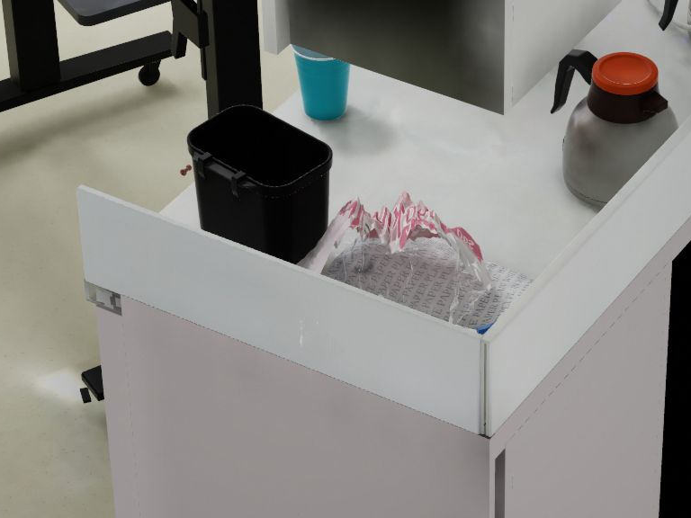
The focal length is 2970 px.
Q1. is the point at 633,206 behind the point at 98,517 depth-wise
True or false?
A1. False.

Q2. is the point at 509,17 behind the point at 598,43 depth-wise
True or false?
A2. False.

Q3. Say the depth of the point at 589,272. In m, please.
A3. About 3.85m.

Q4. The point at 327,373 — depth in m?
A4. About 3.85m.

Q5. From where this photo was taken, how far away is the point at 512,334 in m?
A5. About 3.70m.

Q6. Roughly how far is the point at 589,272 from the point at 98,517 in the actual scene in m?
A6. About 1.36m.

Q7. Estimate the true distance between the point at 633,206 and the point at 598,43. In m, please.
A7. About 0.59m.

